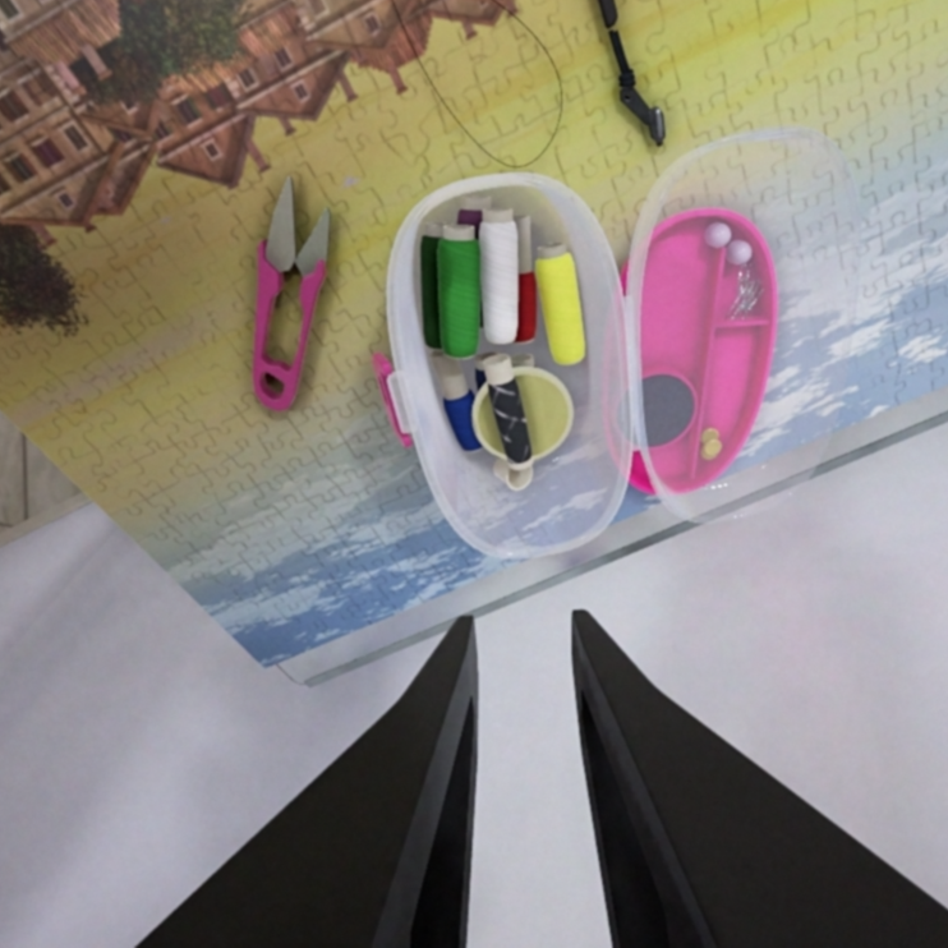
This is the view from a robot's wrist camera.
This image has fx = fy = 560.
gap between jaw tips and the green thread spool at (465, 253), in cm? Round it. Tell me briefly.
About 15 centimeters from the green thread spool at (465, 253).
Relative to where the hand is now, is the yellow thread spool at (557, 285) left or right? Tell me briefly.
Right, I think.
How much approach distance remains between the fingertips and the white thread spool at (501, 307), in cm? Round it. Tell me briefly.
That'd be 14 centimeters.
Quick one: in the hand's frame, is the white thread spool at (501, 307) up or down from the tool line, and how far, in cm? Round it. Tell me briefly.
Move the gripper 4 centimeters up.
